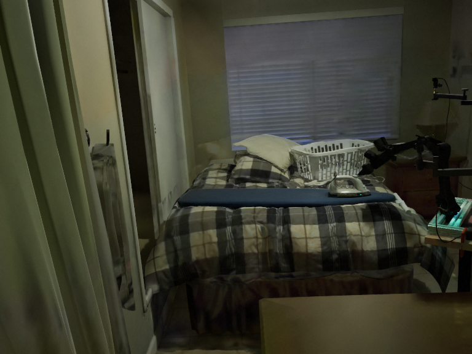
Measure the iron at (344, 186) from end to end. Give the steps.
Physical size ~ 21.6 cm
Opposite edges: (328, 186), (364, 186)
Size in pixels = 364 - 328 = 36 px
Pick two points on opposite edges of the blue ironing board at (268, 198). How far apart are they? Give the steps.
Physical size ~ 139.0 cm
Opposite edges: (181, 196), (404, 202)
Size in pixels = sqrt((404 - 181)**2 + (202 - 196)**2) = 223 px
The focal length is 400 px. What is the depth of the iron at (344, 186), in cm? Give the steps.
Distance from the camera = focal length * physical size / size in pixels = 400 * 21.6 / 36 = 240.0 cm
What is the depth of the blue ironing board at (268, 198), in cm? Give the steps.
Distance from the camera = focal length * physical size / size in pixels = 400 * 139.0 / 223 = 249.3 cm
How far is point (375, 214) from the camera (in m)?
2.233
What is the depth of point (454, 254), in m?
3.196
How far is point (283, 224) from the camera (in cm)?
227.2
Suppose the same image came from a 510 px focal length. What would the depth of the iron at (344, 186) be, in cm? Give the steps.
Distance from the camera = focal length * physical size / size in pixels = 510 * 21.6 / 36 = 306.0 cm
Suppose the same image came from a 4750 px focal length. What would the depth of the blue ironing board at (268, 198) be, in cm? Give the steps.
Distance from the camera = focal length * physical size / size in pixels = 4750 * 139.0 / 223 = 2960.8 cm
